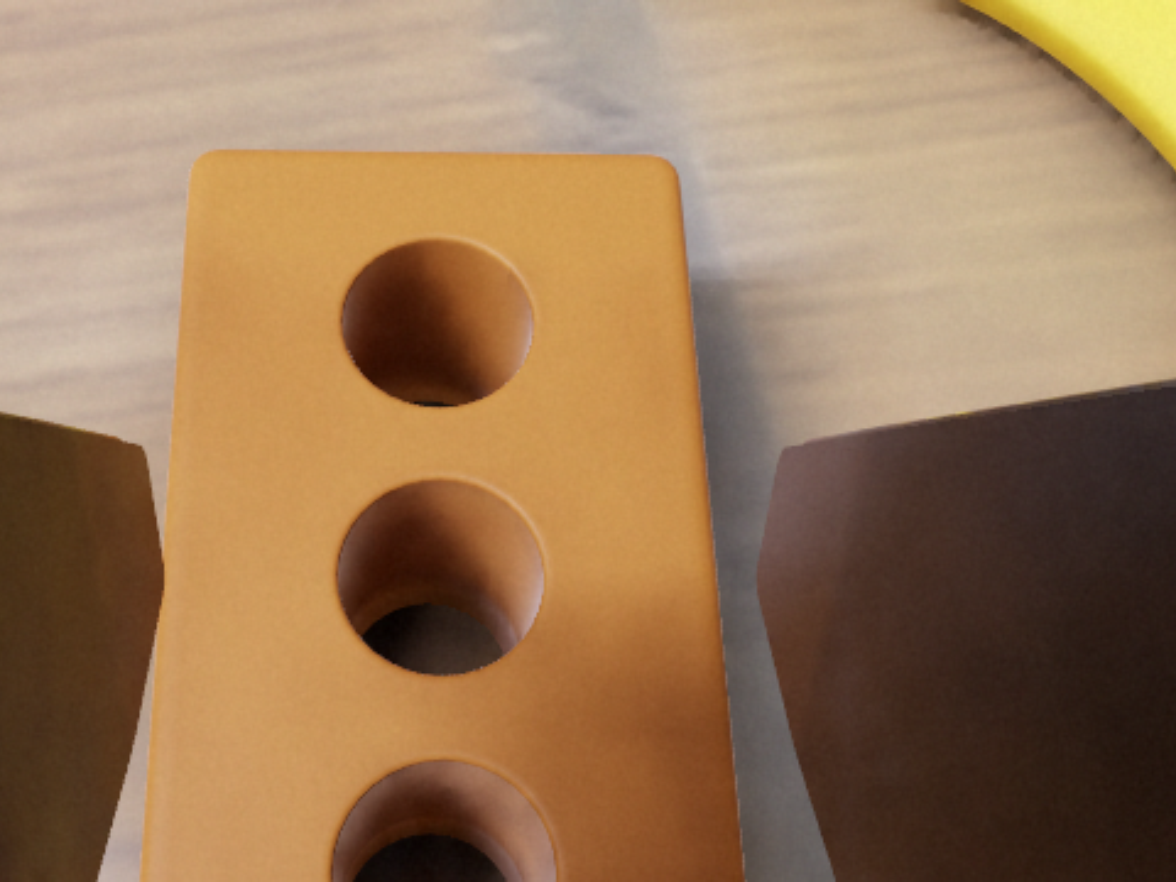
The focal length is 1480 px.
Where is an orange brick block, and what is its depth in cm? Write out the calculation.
Location: (491, 263)
Edge pixels: (442, 152), (442, 835)
Span in the image = 835 - 152 = 683 px
True span ~ 7.4 cm
Distance = focal length * true span / span in the image = 1480 * 7.4 / 683 = 16.0 cm
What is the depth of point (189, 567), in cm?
14.2
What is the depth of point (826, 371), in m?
0.199
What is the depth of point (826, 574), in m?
0.079
